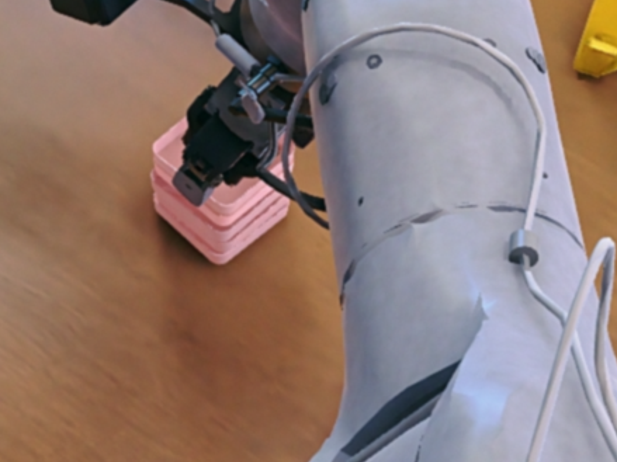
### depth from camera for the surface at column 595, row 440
about 378 mm

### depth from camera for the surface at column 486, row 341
about 404 mm

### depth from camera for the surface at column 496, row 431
about 360 mm

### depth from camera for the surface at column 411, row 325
about 441 mm

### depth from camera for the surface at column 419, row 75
about 491 mm

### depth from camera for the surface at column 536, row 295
about 426 mm

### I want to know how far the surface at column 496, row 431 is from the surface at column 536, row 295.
about 75 mm

